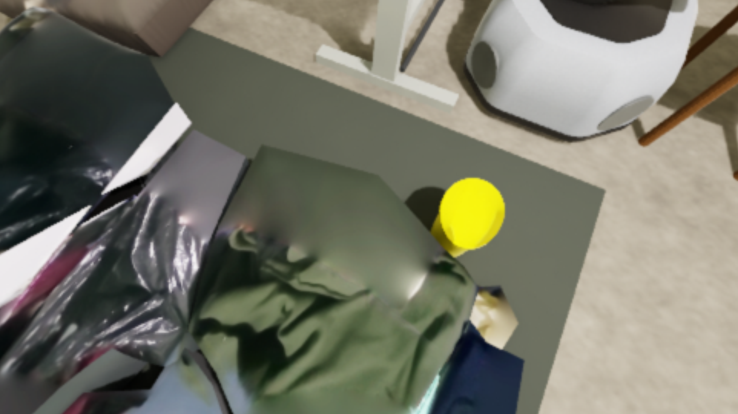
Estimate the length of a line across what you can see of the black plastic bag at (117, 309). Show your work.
True span ≈ 29.0 cm
Endpoints: (70, 269), (176, 360)
Span in the image = √((176 − 70)² + (360 − 269)²) = 140 px
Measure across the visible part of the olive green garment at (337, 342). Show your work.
True span ≈ 52.4 cm
Endpoints: (204, 272), (428, 390)
Span in the image = √((428 − 204)² + (390 − 272)²) = 253 px
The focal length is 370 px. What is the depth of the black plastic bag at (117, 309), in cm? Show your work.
Distance from the camera = focal length × true span / span in the image = 370 × 29.0 / 140 = 76.6 cm
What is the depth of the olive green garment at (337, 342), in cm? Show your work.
Distance from the camera = focal length × true span / span in the image = 370 × 52.4 / 253 = 76.6 cm
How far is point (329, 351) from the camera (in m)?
0.734
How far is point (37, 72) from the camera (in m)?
1.058
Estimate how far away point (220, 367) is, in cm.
76.1
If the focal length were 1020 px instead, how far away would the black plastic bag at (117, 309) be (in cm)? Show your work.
Distance from the camera = focal length × true span / span in the image = 1020 × 29.0 / 140 = 211.3 cm
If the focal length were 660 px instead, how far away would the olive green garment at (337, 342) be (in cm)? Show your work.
Distance from the camera = focal length × true span / span in the image = 660 × 52.4 / 253 = 136.7 cm
